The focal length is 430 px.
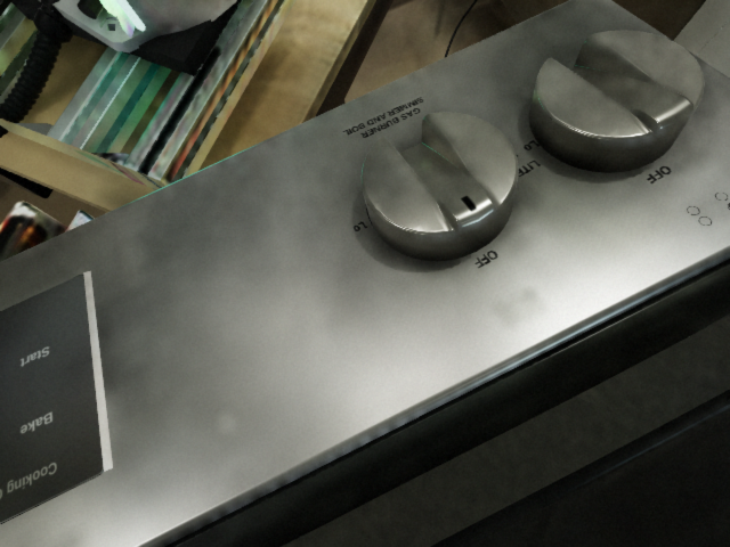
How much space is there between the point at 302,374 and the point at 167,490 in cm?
5.1

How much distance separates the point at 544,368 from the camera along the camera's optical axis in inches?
5.16

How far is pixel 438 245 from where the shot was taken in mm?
137

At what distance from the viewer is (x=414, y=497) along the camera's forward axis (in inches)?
4.13

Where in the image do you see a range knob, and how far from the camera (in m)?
(476, 171), 0.139 m

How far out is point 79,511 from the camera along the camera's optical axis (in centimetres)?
12.7

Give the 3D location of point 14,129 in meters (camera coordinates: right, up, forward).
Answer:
(-0.315, 0.130, 0.387)

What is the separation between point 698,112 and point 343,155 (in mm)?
131

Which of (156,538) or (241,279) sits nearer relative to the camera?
(156,538)

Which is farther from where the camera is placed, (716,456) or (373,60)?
(373,60)

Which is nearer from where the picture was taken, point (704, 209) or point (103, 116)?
point (704, 209)

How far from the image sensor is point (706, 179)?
142 millimetres

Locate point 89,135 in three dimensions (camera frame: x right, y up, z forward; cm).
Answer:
(-23.0, 11.6, 36.0)

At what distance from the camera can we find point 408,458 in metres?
0.13

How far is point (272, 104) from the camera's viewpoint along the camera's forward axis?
0.40 metres

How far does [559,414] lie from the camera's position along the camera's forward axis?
0.11m

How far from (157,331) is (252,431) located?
53 millimetres

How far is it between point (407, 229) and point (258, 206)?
0.223 ft
